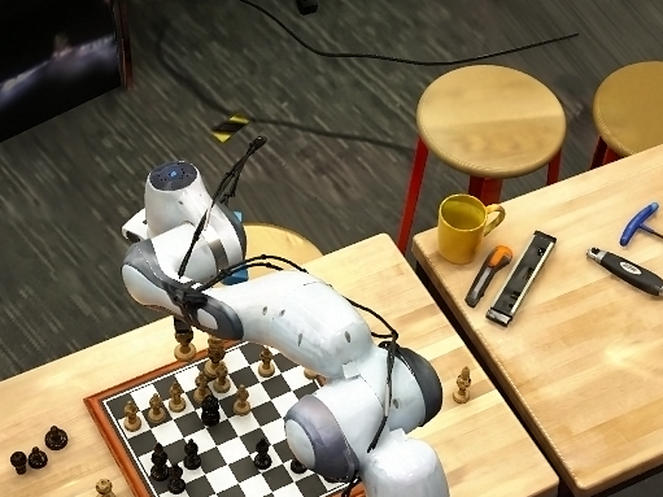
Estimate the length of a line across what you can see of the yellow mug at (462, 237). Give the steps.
True size ≈ 12.5 cm
Endpoints: (454, 264), (476, 198)
Size in pixels = √((476 − 454)² + (264 − 198)²) = 70 px
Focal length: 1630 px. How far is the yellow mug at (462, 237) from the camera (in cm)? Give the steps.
Depth = focal length × true size ÷ size in pixels = 1630 × 12.5 ÷ 70 = 291.1 cm
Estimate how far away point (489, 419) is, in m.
2.745
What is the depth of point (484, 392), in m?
2.779
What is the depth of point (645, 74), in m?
3.754
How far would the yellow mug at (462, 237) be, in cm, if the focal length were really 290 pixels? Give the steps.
Depth = focal length × true size ÷ size in pixels = 290 × 12.5 ÷ 70 = 51.8 cm
